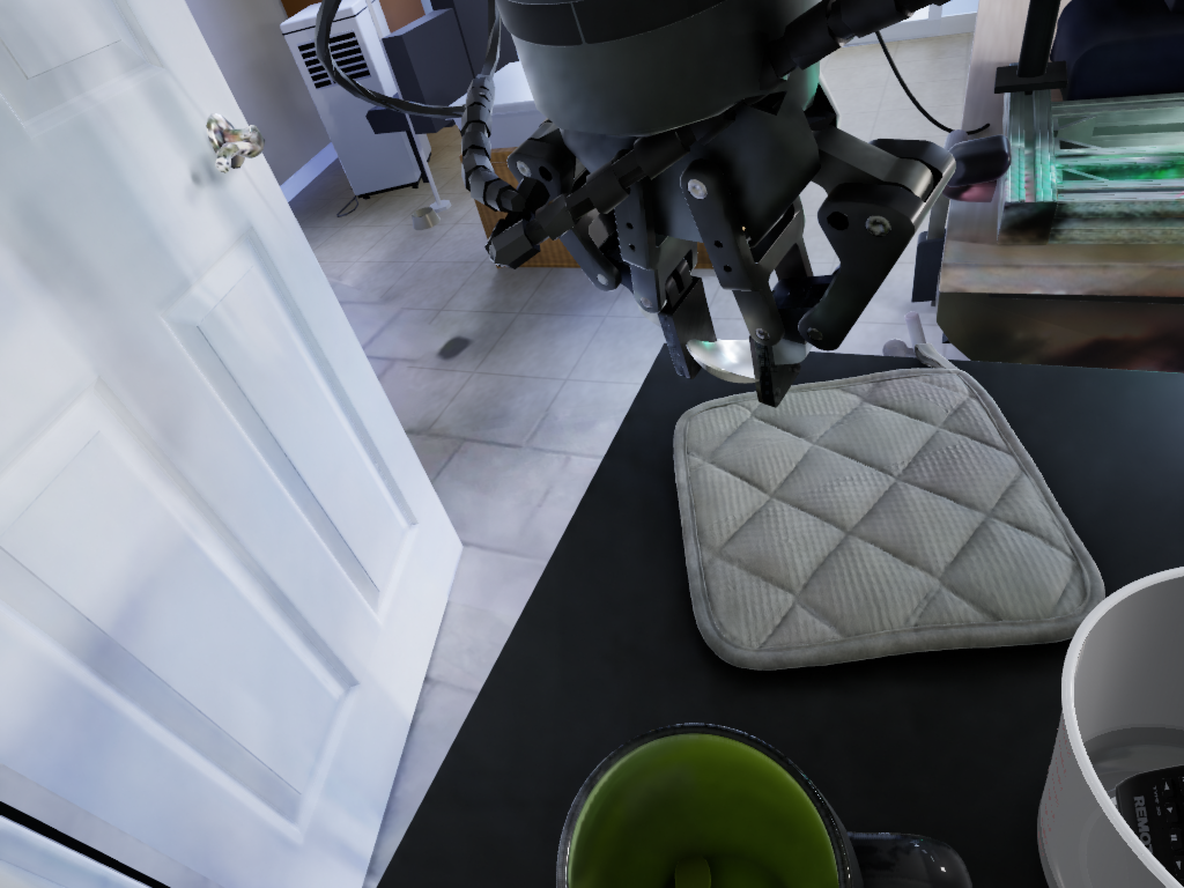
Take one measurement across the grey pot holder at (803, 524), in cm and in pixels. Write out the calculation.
Physical size ~ 20.9 cm
Opposite edges: (682, 531), (1047, 485)
Size in the image = sqrt((1047 - 682)**2 + (531 - 485)**2) = 368 px
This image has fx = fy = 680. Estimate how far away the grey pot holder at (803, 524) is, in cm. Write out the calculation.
Depth = focal length * physical size / size in the image = 680 * 20.9 / 368 = 38.6 cm
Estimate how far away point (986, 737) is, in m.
0.314
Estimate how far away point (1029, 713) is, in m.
0.317
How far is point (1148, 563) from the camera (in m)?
0.359
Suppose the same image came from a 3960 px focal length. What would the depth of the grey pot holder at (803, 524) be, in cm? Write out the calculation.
Depth = focal length * physical size / size in the image = 3960 * 20.9 / 368 = 224.9 cm
